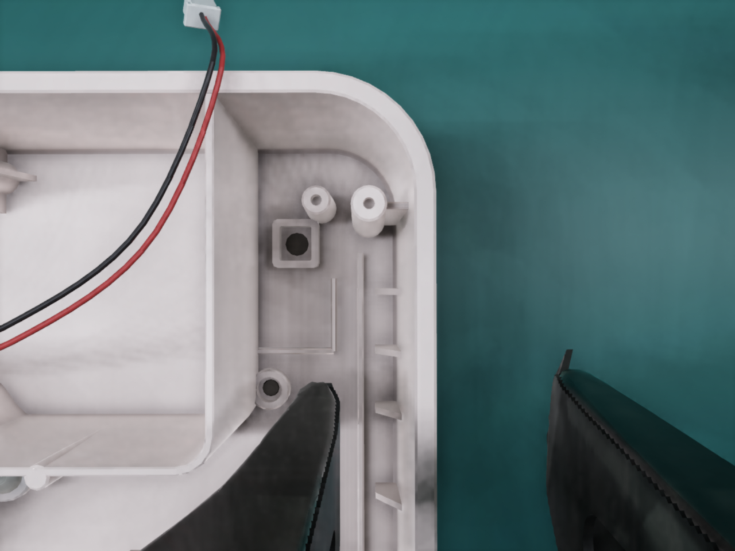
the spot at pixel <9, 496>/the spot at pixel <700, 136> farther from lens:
the spot at pixel <700, 136>
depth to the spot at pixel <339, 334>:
13.2 cm
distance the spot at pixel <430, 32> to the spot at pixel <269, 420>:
7.1 cm
